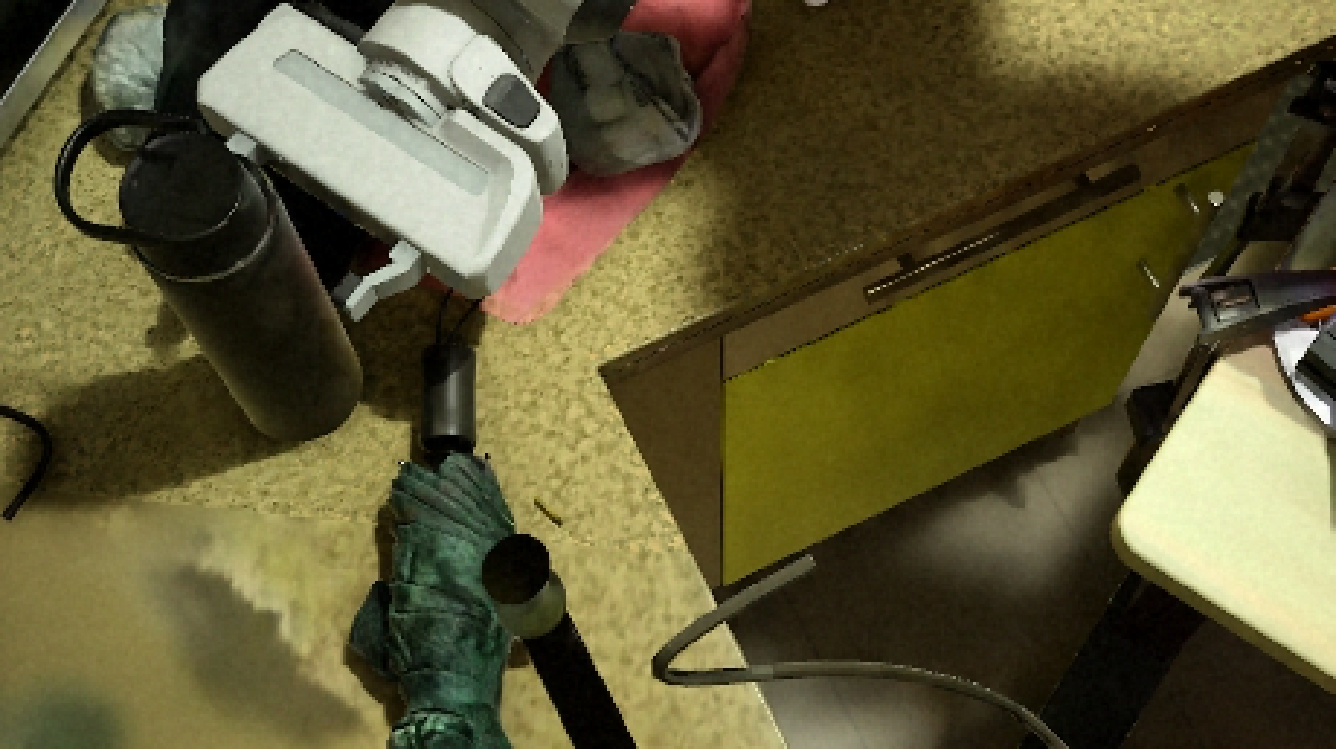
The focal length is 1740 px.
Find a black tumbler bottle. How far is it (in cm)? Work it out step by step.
Position in the image: (242, 323)
Endpoints: (206, 358), (318, 279)
Apparent size = sqrt((318 - 206)^2 + (358 - 279)^2) = 137 px
Actual size: about 7.3 cm
Distance = focal length * actual size / apparent size = 1740 * 7.3 / 137 = 92.7 cm
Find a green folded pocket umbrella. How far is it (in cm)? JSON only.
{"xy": [425, 648], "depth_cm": 91.2}
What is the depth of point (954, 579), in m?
1.840
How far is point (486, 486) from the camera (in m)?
0.957
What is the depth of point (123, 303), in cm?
106.7
